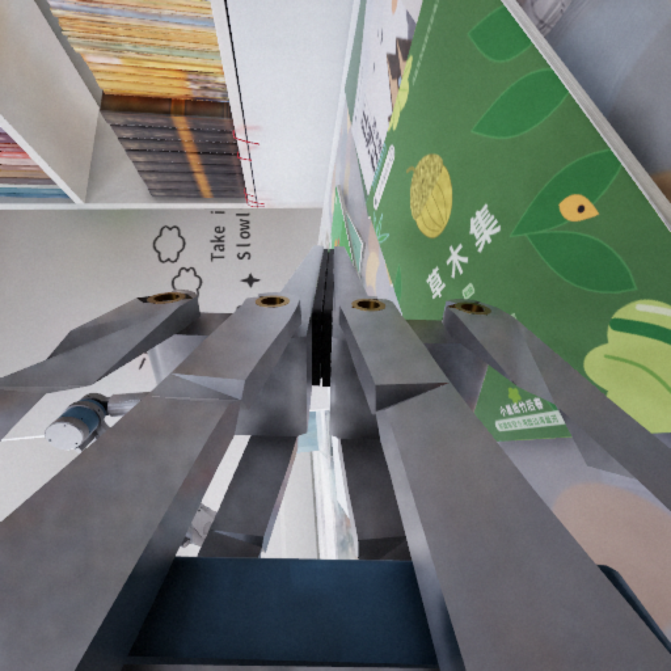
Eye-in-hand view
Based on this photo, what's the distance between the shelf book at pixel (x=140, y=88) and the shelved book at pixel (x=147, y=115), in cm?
About 4.0 cm, straight-line.

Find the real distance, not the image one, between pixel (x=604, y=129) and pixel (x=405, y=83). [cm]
Around 14.0 cm, point to point.

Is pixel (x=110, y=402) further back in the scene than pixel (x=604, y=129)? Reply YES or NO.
YES.

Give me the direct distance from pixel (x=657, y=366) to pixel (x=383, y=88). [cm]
The distance is about 27.5 cm.

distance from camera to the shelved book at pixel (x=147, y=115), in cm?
Somewhere near 54.8 cm.

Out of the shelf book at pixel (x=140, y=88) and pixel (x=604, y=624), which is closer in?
Pixel (x=604, y=624), it seems.

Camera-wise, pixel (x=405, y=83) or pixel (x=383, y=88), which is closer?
Pixel (x=405, y=83), it seems.

